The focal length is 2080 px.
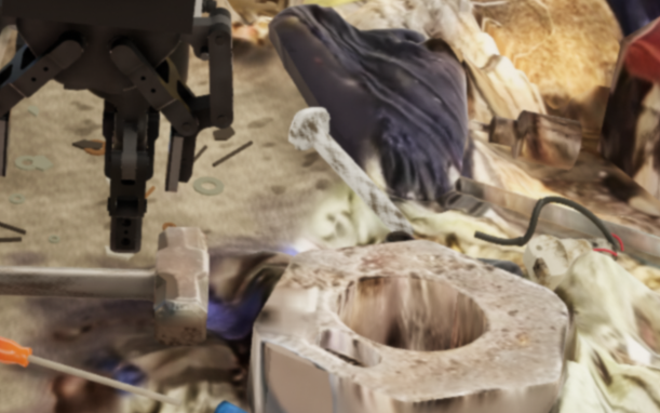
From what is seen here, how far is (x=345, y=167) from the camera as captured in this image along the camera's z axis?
169.9 centimetres

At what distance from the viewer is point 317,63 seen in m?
1.790

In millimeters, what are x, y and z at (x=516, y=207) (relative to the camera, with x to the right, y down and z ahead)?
(154, 0, 1722)

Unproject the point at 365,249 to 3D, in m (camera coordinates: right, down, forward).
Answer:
(0.027, 0.032, 1.554)

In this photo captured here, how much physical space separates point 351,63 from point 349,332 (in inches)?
16.57

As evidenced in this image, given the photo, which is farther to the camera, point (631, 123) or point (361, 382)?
point (631, 123)

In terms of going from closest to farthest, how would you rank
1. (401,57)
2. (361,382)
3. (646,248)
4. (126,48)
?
(126,48)
(361,382)
(646,248)
(401,57)

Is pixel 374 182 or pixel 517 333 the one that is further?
pixel 374 182

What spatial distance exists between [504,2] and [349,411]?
0.637m

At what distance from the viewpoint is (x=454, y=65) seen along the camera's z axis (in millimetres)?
1789

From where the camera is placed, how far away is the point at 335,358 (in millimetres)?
1401

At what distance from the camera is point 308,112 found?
172.6 centimetres

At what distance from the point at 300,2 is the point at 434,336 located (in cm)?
49.1

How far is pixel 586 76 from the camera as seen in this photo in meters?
1.877

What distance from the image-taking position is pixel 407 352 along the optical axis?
1.418 meters

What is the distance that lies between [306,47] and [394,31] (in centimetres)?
9.3

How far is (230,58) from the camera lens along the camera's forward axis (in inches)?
42.19
